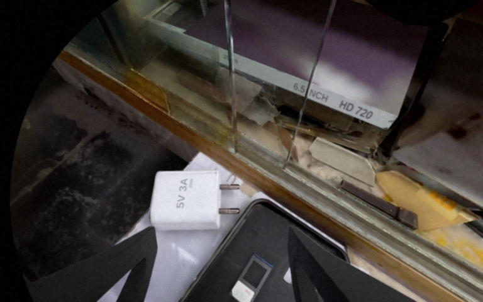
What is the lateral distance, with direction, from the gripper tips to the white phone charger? 1.9 cm to the left.
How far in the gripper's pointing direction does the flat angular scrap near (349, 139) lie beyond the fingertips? About 8.6 cm.
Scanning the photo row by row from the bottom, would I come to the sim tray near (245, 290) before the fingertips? Yes.
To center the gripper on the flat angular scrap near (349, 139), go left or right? Right.
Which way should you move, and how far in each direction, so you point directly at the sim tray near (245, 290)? 1.2 cm to the right, then 6.4 cm down.
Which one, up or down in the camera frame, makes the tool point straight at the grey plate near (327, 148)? Up.
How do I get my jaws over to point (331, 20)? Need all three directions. 8.0 cm to the right, then 10.7 cm up, then 12.5 cm forward.
